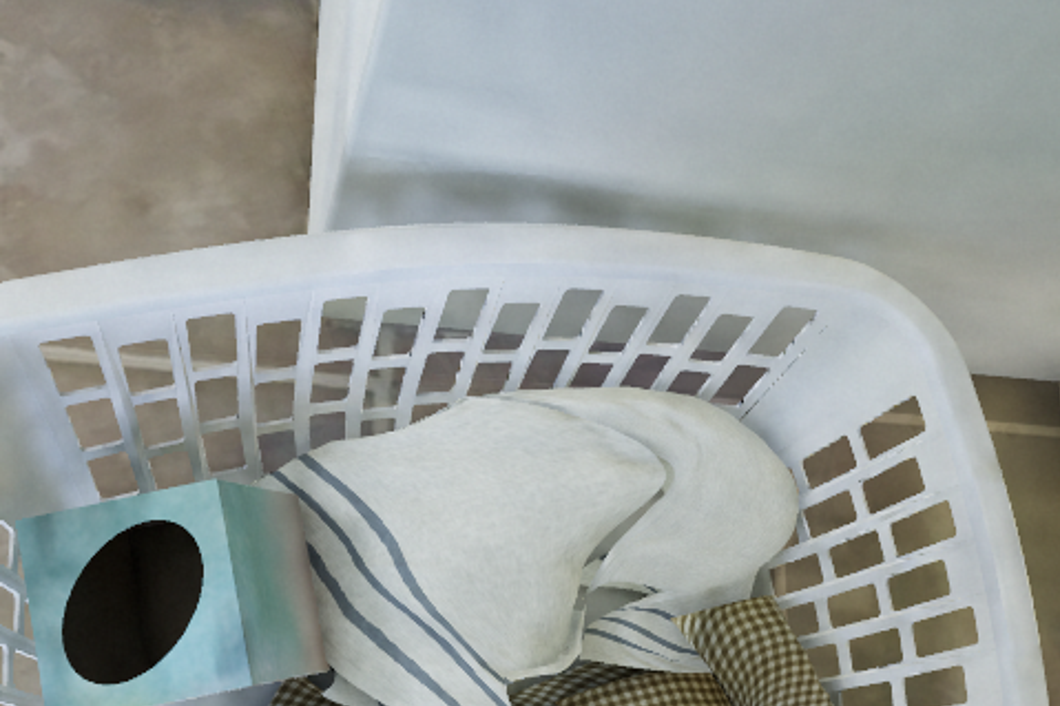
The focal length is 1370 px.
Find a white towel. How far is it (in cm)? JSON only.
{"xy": [483, 494], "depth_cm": 84.1}
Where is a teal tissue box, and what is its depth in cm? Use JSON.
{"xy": [169, 576], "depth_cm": 85.9}
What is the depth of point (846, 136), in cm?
73.5
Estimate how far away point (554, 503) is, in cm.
85.4
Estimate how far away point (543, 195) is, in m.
0.790
